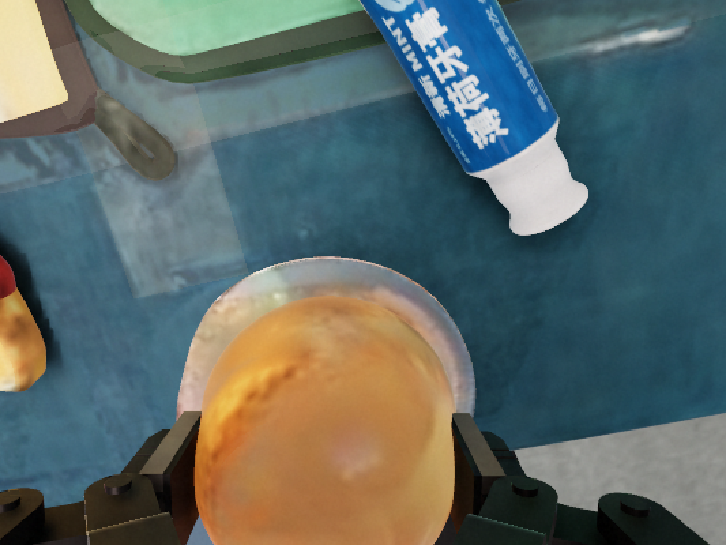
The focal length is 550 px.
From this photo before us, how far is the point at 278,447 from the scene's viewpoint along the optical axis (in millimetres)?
118

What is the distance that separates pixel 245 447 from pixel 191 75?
148 mm

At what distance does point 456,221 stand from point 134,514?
0.17 metres

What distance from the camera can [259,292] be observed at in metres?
0.16

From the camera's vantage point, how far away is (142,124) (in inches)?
8.40

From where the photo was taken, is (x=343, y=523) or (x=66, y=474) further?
(x=66, y=474)

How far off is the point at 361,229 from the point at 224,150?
0.213 ft

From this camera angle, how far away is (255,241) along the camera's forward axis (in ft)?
0.77

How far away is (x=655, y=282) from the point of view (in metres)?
0.25

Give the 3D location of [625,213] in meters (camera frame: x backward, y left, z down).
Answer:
(-0.238, -0.110, -0.025)

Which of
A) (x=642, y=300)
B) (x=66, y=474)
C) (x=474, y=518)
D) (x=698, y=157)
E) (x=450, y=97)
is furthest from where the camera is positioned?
(x=66, y=474)

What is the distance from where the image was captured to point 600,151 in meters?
0.23

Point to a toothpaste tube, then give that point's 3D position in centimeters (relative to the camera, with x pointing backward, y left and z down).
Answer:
(488, 82), at (-17.9, -4.0, -6.1)

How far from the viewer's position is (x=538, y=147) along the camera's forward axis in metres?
0.19

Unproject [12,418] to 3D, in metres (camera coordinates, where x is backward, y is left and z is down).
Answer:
(-0.263, 0.170, 0.071)

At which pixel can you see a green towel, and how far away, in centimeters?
(277, 60), 20.7 centimeters

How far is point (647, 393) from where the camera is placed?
270 mm

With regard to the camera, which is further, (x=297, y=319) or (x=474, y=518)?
(x=297, y=319)

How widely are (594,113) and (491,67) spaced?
2.67 inches
